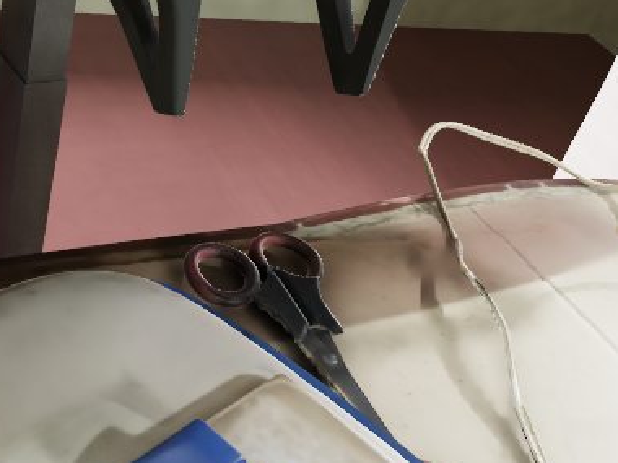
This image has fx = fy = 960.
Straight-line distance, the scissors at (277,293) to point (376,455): 13.4 cm.
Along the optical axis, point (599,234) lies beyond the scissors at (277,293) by 14.2 cm.
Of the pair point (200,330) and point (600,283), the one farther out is point (600,283).
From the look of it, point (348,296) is 44.0 cm from the camera.
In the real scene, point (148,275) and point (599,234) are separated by 26.6 cm, point to point.
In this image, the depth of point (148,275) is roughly 41.0 cm.
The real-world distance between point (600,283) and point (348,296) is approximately 14.7 cm.
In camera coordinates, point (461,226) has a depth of 51.5 cm.
